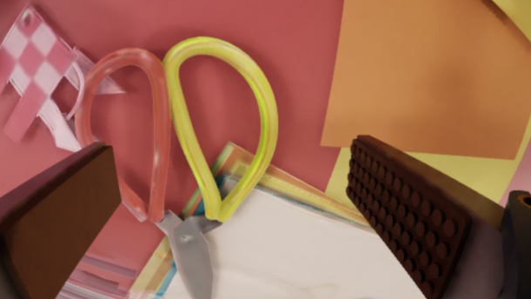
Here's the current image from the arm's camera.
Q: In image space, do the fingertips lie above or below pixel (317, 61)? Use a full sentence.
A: The fingertips appear below pixel (317, 61) in the image.
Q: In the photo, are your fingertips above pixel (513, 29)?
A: No.
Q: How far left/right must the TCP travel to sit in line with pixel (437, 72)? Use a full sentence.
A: The lateral shift required before the jaws line up with pixel (437, 72) is 12.7 centimeters right.
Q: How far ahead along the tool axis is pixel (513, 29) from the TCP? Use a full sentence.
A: Along the tool axis, pixel (513, 29) sits beyond the tool tip by 4.9 centimeters.
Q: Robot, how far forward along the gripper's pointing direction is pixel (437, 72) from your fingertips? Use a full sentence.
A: Projected onto the approach axis, the distance from the fingertips to pixel (437, 72) comes to 5.3 centimeters.
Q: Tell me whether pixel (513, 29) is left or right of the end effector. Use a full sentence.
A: Relative to the gripper, pixel (513, 29) is on the right.
